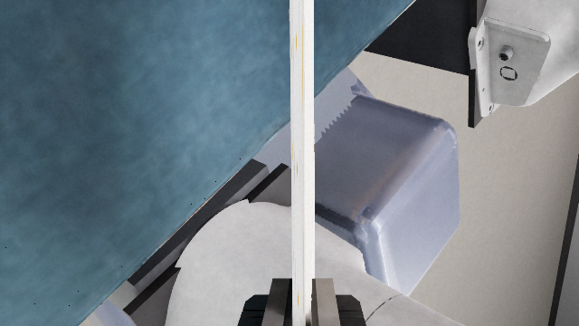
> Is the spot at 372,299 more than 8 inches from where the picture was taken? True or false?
True.
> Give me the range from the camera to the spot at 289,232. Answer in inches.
Around 16.0 inches.
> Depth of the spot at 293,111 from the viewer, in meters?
Around 0.119 meters.
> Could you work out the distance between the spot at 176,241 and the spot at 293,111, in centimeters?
Around 29.7 centimeters.
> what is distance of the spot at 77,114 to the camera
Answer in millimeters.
Around 296 millimeters.
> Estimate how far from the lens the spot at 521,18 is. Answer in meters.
Around 0.609 meters.
